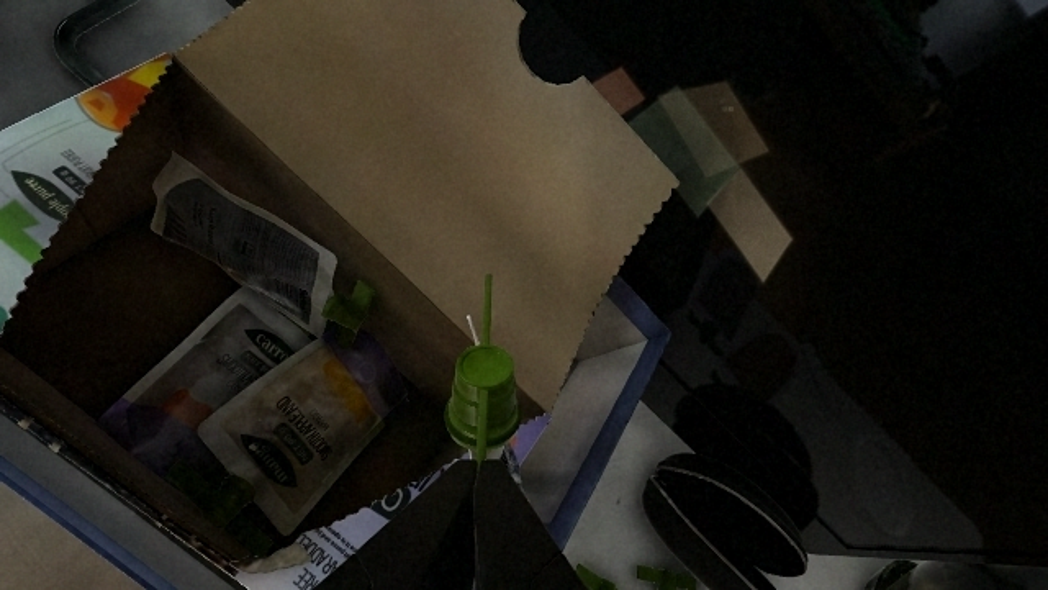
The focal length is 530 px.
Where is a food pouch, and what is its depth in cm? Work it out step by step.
Pixel: (492, 423)
Opposite edges: (451, 390), (515, 386)
Span in the image = √((515 - 451)² + (390 - 386)²) = 64 px
Physical span ≈ 1.4 cm
Distance from the camera = focal length × physical span / span in the image = 530 × 1.4 / 64 = 11.6 cm
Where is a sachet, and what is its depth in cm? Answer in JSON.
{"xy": [262, 241], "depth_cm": 29.2}
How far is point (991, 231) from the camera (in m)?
0.24
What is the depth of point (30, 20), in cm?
34.3
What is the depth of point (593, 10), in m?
0.26
